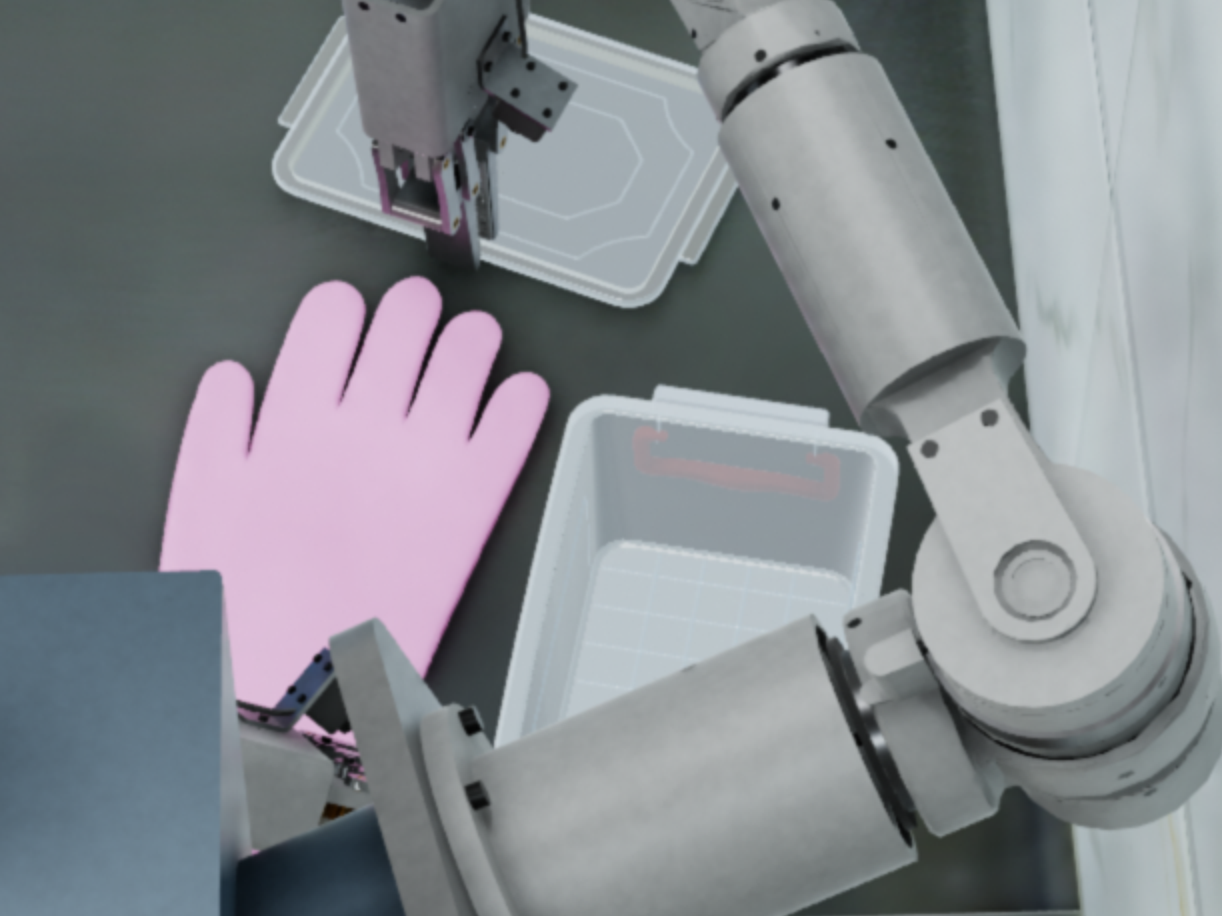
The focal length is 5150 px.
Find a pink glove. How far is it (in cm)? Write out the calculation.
Pixel: (293, 519)
Edge pixels: (188, 422), (475, 556)
Size in the image = √((475 − 188)² + (556 − 422)²) = 317 px
Real size ≈ 14.3 cm
Distance from the camera = focal length × real size ÷ size in the image = 5150 × 14.3 ÷ 317 = 232.3 cm
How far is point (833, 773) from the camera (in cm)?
152.8
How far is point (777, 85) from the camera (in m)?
1.670
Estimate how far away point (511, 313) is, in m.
2.285
